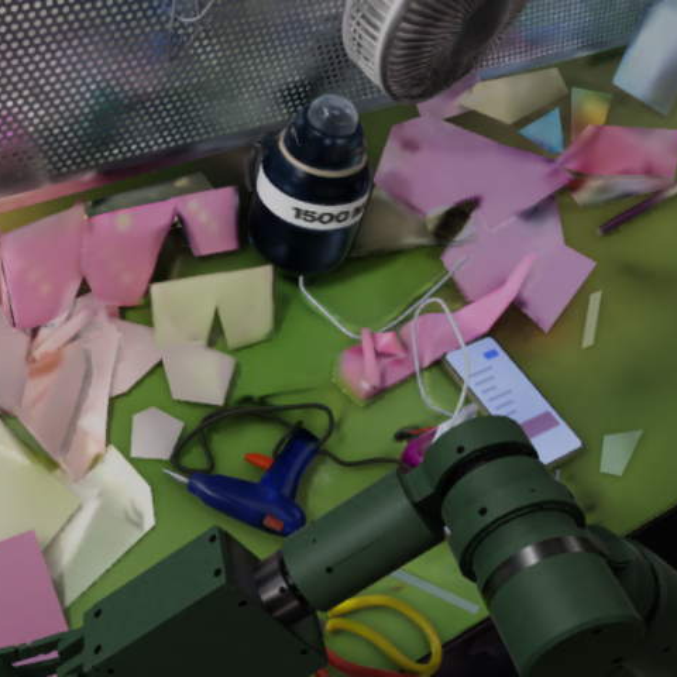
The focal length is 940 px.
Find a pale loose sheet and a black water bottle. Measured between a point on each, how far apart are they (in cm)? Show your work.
Pale loose sheet: pixel (69, 556), depth ≈ 77.8 cm
Black water bottle: pixel (292, 195), depth ≈ 94.8 cm
Difference in the image plane ≈ 37.8 cm
Depth difference = 94.8 - 77.8 = 17.0 cm
Distance = sqrt(difference in the image plane^2 + depth difference^2) = sqrt(37.8^2 + 17.0^2) = 41.4 cm
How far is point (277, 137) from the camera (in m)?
0.970
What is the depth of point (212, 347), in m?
0.932
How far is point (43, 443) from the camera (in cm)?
81.9
